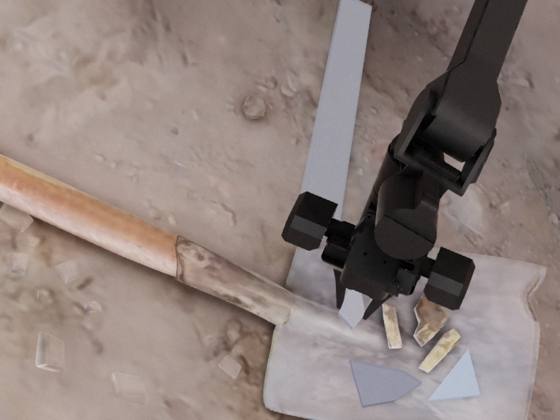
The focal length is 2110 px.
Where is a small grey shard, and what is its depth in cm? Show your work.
Pixel: (379, 386)
Endpoints: (355, 383), (410, 374)
Span in the image = √((410 − 355)² + (383 − 374)²) = 56 px
True span ≈ 5.9 cm
Depth = focal length × true span ÷ span in the image = 2110 × 5.9 ÷ 56 = 222.3 cm
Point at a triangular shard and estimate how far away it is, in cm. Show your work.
Pixel: (464, 370)
Endpoints: (447, 375), (474, 396)
Span in the image = √((474 − 447)² + (396 − 375)²) = 34 px
True span ≈ 3.5 cm
Depth = focal length × true span ÷ span in the image = 2110 × 3.5 ÷ 34 = 217.2 cm
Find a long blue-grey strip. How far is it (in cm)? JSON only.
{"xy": [329, 180], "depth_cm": 225.9}
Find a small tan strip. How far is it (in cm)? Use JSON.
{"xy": [390, 334], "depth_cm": 214.6}
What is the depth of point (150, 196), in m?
2.142
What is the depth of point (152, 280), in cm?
210.0
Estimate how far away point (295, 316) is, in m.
2.133
